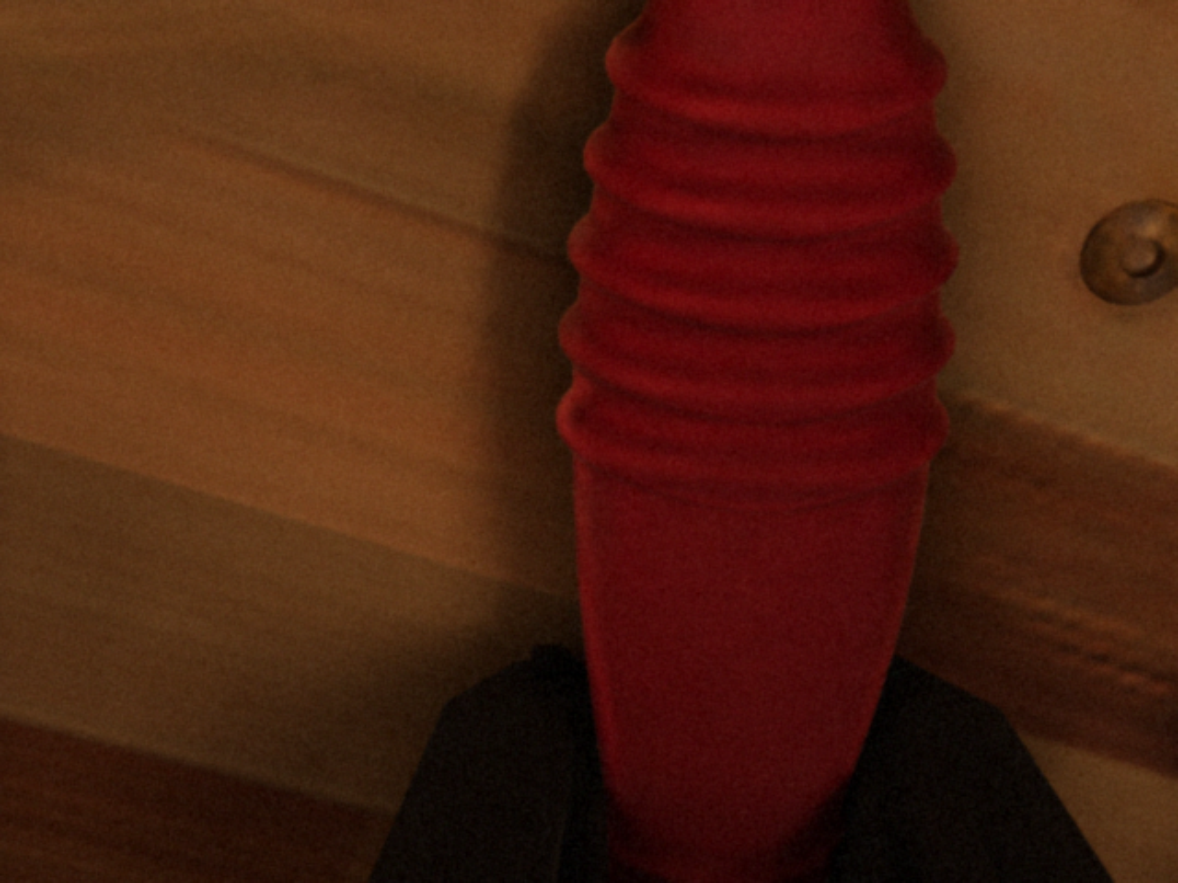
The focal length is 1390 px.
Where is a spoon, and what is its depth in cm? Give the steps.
Position in the image: (781, 335)
Endpoints: (561, 437), (943, 445)
Apparent span = √((943 − 561)² + (445 − 437)²) = 382 px
True span ≈ 2.4 cm
Depth = focal length × true span ÷ apparent span = 1390 × 2.4 ÷ 382 = 8.7 cm
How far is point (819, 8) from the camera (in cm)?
7.5
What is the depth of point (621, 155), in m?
0.079
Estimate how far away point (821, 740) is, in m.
0.094
